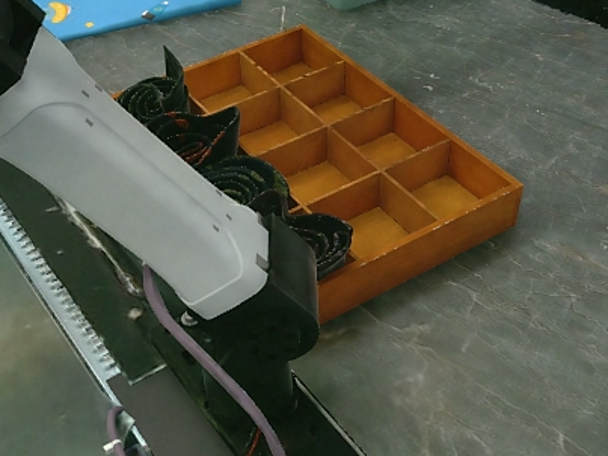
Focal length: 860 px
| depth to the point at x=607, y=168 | 87.4 cm |
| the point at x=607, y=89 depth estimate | 97.3 cm |
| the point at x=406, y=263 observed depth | 74.7 cm |
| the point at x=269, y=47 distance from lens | 97.6 cm |
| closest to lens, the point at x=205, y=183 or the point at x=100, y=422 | The point at x=205, y=183 |
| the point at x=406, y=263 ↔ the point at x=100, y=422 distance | 28.6 cm |
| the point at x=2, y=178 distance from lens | 86.6 cm |
